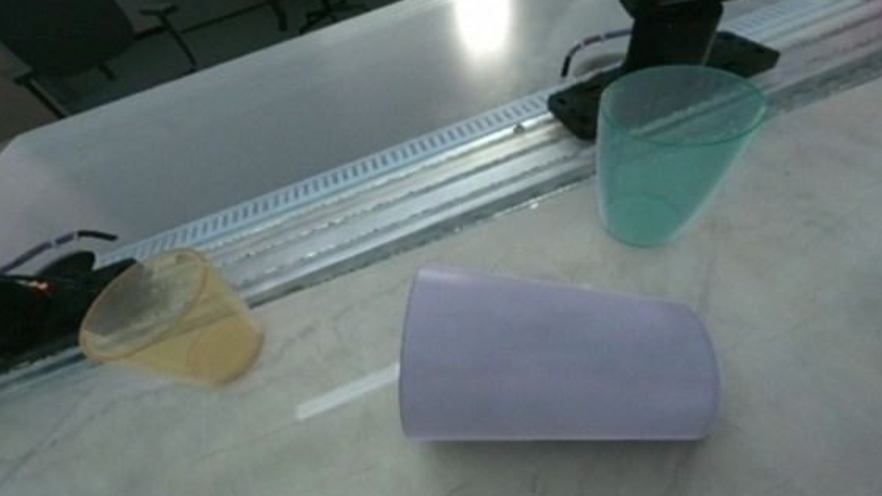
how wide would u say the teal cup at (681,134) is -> approx. 7.7 centimetres
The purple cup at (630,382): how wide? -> approx. 6.6 centimetres
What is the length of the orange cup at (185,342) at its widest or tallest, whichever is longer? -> approx. 9.5 centimetres
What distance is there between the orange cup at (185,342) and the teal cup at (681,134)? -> approx. 33.0 centimetres
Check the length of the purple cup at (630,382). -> approx. 12.9 centimetres
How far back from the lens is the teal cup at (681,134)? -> approx. 23.8 centimetres
